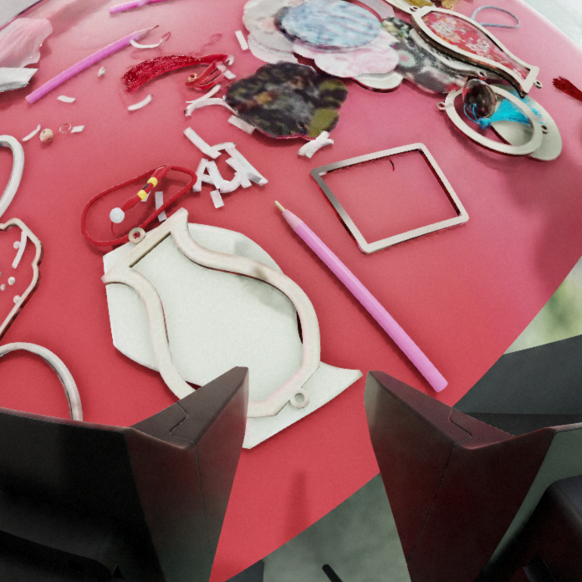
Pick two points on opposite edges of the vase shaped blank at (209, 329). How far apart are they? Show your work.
Physical size ≈ 5.9 cm
Endpoints: (184, 380), (238, 275)
Apparent size = √((238 - 184)² + (380 - 275)²) = 118 px
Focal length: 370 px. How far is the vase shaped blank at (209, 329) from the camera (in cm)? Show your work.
Distance = focal length × physical size / apparent size = 370 × 5.9 / 118 = 18.5 cm
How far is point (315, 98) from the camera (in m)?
0.215
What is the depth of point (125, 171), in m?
0.203
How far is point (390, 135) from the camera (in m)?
0.212
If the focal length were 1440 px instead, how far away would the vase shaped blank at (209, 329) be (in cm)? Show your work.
Distance = focal length × physical size / apparent size = 1440 × 5.9 / 118 = 72.0 cm
